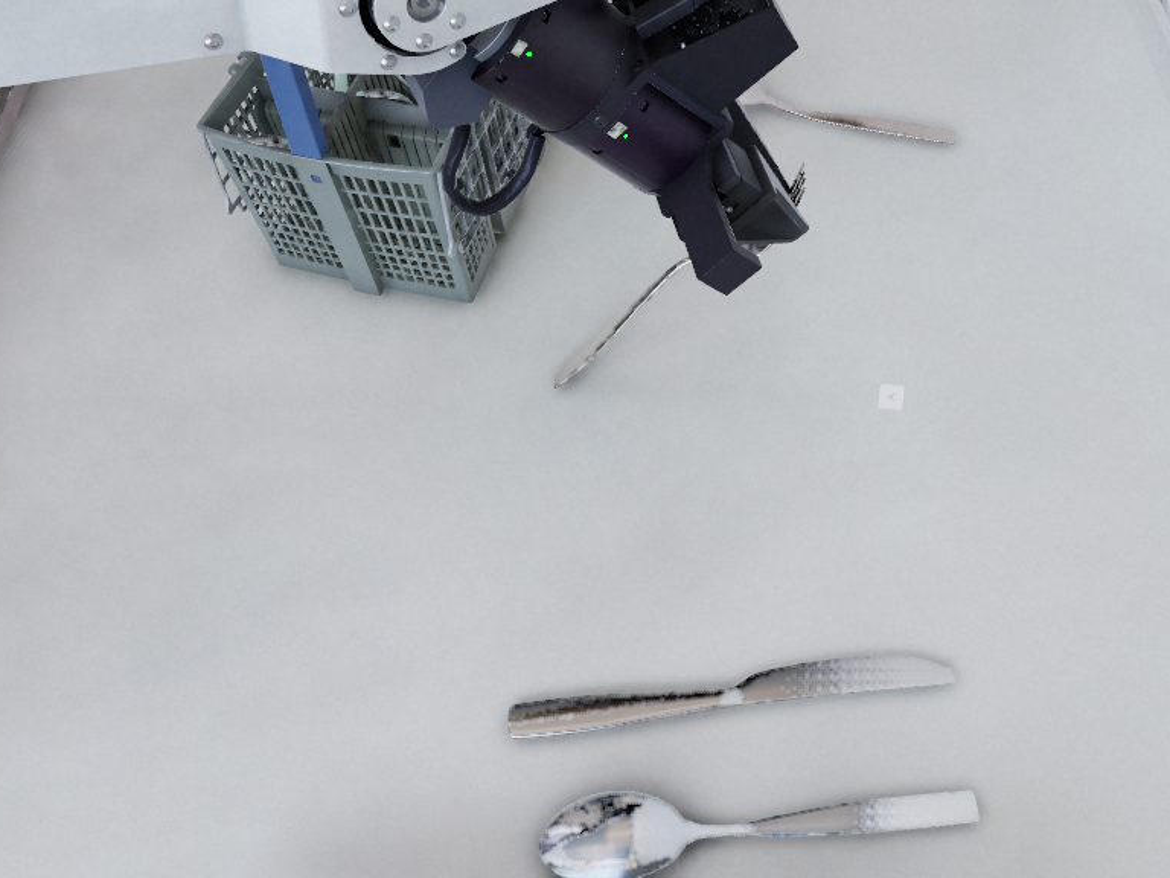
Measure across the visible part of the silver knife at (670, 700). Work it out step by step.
Real span ≈ 22.2 cm
Edge pixels: (507, 723), (939, 664)
Span in pixels = √((939 - 507)² + (723 - 664)²) = 436 px
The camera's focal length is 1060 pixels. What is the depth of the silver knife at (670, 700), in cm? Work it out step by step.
Depth = focal length · real span / span in pixels = 1060 · 22.2 / 436 = 54.0 cm
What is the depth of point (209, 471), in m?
0.622
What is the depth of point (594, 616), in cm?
56.7
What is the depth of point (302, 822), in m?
0.513
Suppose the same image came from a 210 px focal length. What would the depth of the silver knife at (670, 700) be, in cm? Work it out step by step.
Depth = focal length · real span / span in pixels = 210 · 22.2 / 436 = 10.7 cm
